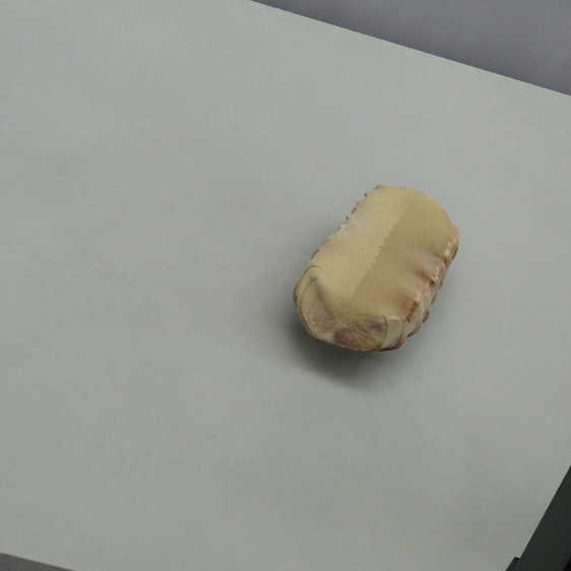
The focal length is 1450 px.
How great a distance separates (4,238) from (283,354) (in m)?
0.175

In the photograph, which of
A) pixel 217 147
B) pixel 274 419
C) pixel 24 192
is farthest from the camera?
pixel 217 147

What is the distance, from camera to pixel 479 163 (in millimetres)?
1048

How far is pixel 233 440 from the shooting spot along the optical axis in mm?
775

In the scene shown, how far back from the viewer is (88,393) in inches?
30.26

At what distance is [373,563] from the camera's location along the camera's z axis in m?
0.740

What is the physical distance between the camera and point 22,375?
76.4cm

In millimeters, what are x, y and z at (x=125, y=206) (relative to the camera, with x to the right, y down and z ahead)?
(-99, -49, 893)

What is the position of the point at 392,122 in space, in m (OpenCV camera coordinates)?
(0.078, -0.118, 1.055)

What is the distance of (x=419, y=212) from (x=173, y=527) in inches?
11.30

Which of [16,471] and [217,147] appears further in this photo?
[217,147]

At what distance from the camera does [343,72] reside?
3.563 ft

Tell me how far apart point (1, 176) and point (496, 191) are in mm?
354

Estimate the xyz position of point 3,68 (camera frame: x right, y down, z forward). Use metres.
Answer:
(-0.188, -0.144, 0.963)

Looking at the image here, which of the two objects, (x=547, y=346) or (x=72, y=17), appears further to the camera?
(x=72, y=17)

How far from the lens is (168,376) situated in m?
0.796

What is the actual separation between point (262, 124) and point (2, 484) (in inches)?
15.06

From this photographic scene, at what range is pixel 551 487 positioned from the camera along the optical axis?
2.693 feet

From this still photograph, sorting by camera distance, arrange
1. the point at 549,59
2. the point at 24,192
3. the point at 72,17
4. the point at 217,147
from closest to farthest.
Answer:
the point at 24,192
the point at 217,147
the point at 72,17
the point at 549,59

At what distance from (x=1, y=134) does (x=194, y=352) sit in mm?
206

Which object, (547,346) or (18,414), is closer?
(18,414)

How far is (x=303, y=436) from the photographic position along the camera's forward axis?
0.792 metres

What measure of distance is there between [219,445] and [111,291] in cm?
12.3
